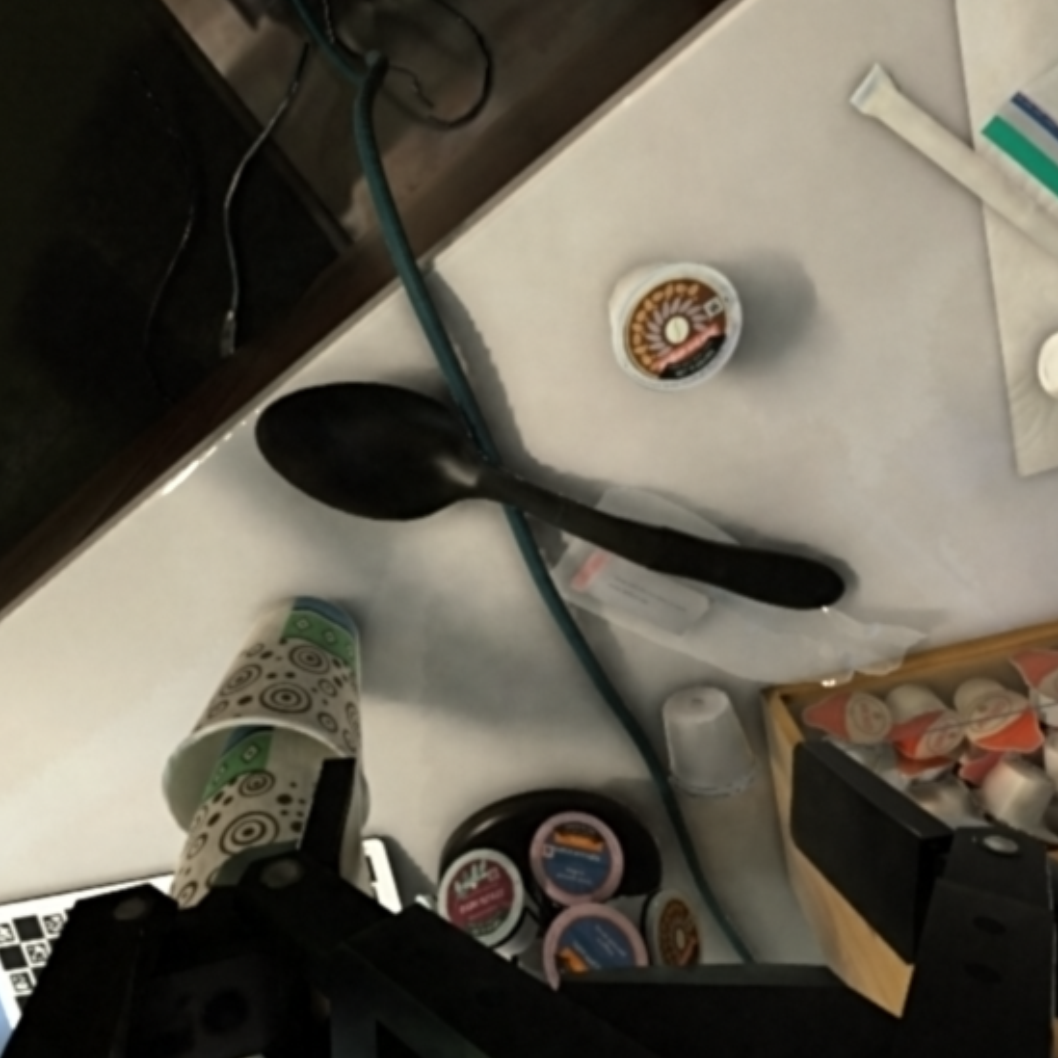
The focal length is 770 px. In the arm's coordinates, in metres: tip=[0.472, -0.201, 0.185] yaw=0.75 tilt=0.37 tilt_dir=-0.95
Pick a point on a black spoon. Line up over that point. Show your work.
Black spoon: pixel (378, 432)
Going straight down, the gripper lands at: (494, 412)
Error right in the picture: about -0.055 m
Error up in the picture: about -0.008 m
Picture right, in the arm's axes = (cos(yaw), sin(yaw)) = (cos(0.75), sin(0.75)) = (0.732, 0.682)
Picture up, in the arm's axes = (-sin(yaw), cos(yaw)) = (-0.682, 0.732)
Move = error right * picture right + error up * picture up = -0.055 * (0.732, 0.682) + (-0.008) * (-0.682, 0.732) = (-0.035, -0.043) m
New position = tip + move = (0.472, -0.201) + (-0.035, -0.043) = (0.437, -0.244) m
Distance to move = sqrt((-0.035)^2 + (-0.043)^2) = 0.055 m
Lined up before moving (within 0.02 m)? 0.055 >= 0.02, so no
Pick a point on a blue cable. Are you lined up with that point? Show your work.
Blue cable: pixel (380, 180)
Going straight down, the gripper lands at: (494, 412)
Error right in the picture: about -0.050 m
Error up in the picture: about 0.099 m
Picture right, in the arm's axes = (cos(yaw), sin(yaw)) = (cos(0.75), sin(0.75)) = (0.732, 0.682)
Picture up, in the arm's axes = (-sin(yaw), cos(yaw)) = (-0.682, 0.732)
Move = error right * picture right + error up * picture up = -0.050 * (0.732, 0.682) + 0.099 * (-0.682, 0.732) = (-0.104, 0.038) m
New position = tip + move = (0.472, -0.201) + (-0.104, 0.038) = (0.368, -0.163) m
Distance to move = sqrt((-0.104)^2 + 0.038^2) = 0.111 m
Lined up (within 0.02 m)? 0.111 >= 0.02, so no
